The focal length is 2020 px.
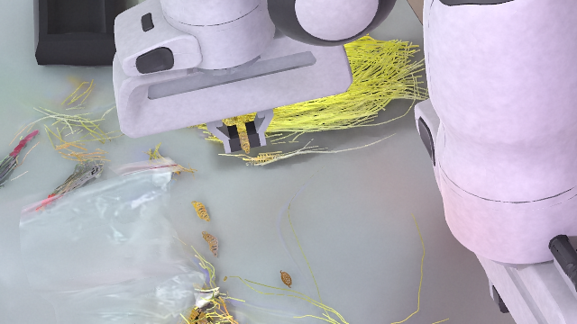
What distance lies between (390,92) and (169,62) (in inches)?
11.04

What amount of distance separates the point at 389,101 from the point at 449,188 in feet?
2.55

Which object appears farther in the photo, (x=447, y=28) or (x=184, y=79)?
(x=184, y=79)

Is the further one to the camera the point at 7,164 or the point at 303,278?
the point at 7,164

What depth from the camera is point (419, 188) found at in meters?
1.74

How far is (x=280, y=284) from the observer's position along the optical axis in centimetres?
167.6

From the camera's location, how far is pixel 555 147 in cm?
100.7

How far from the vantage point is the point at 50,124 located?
187.6 cm

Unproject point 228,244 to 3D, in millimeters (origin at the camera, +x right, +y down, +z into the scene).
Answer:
(-51, 70, 1722)

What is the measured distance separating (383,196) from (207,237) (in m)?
0.15

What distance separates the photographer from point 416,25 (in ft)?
6.26

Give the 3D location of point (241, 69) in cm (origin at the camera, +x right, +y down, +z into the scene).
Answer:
(-3.9, -7.6, 165.8)

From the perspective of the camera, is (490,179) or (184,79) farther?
(184,79)

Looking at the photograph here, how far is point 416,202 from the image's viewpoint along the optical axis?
1728 mm

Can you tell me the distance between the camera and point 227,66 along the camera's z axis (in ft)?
5.37

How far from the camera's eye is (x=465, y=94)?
3.230 feet

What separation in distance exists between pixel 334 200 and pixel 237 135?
101mm

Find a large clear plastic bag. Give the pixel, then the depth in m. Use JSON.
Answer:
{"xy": [128, 266], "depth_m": 1.695}
